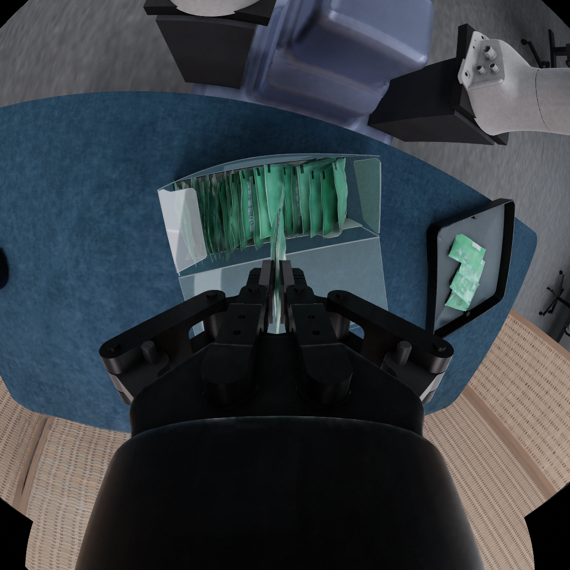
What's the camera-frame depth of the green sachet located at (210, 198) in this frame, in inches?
The depth is 10.5 in.
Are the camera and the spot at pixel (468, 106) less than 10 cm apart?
no
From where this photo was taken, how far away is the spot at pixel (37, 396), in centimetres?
Depth: 39.6 cm.
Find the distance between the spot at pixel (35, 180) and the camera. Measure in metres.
That's 0.243 m.
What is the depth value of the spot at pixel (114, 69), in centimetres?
64.7 cm.
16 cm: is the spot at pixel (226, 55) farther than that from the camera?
yes
